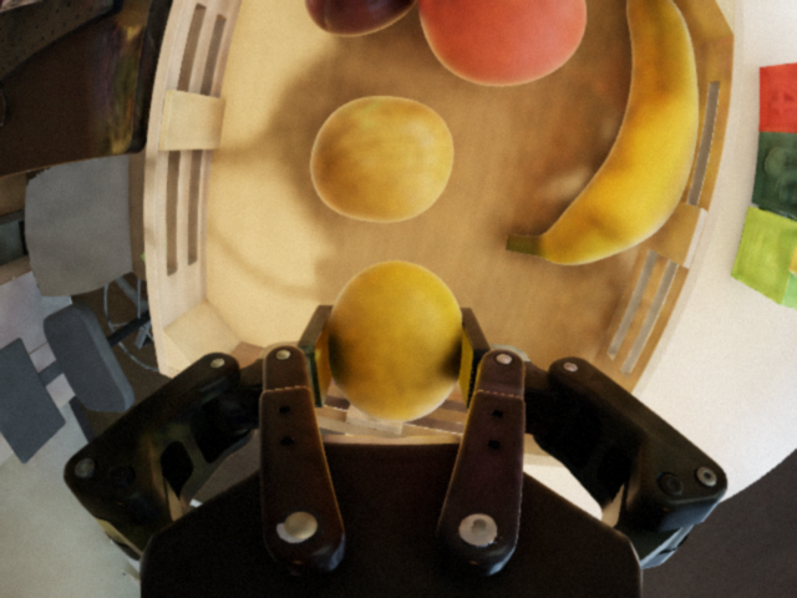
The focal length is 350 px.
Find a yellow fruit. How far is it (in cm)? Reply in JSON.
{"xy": [421, 333], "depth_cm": 10.7}
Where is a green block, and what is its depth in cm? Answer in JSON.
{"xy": [767, 238], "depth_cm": 13.7}
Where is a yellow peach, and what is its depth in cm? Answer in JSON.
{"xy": [375, 183], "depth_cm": 12.4}
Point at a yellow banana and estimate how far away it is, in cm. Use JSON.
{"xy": [585, 231], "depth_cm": 14.8}
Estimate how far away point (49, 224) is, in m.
0.593
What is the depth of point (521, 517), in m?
0.048
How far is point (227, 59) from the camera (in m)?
0.154
